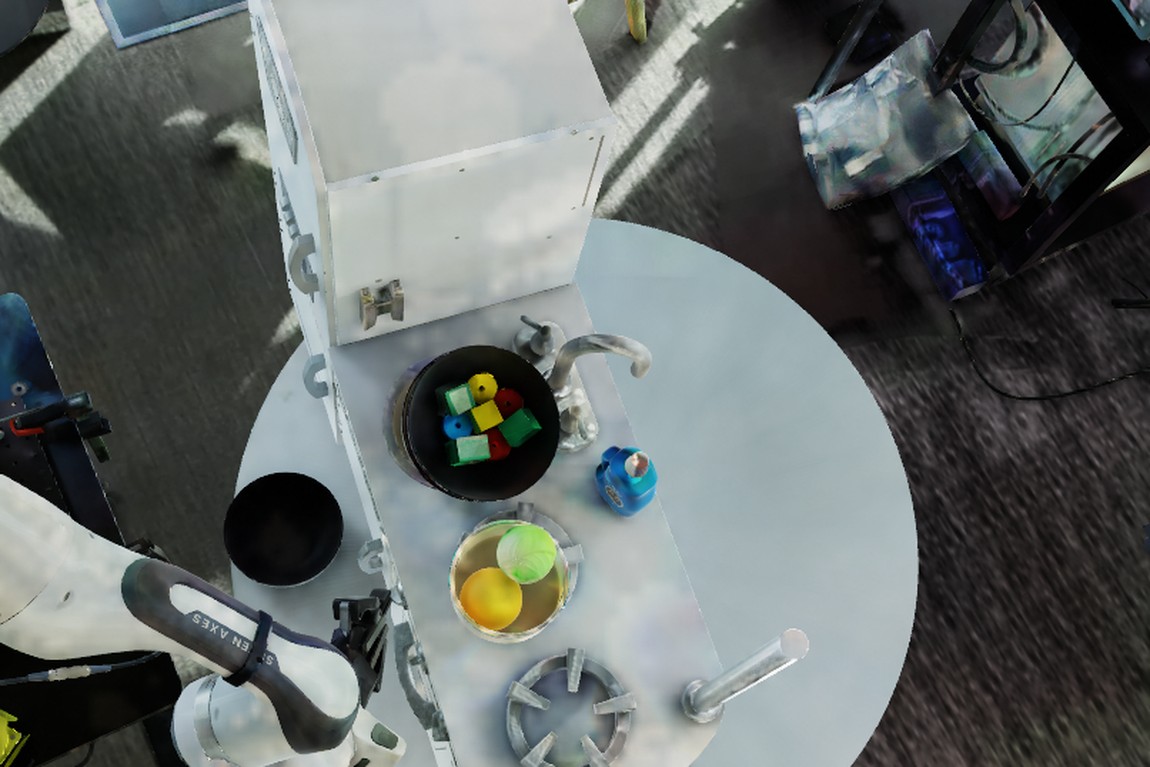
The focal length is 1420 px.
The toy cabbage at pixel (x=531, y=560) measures 0.06 metres across.
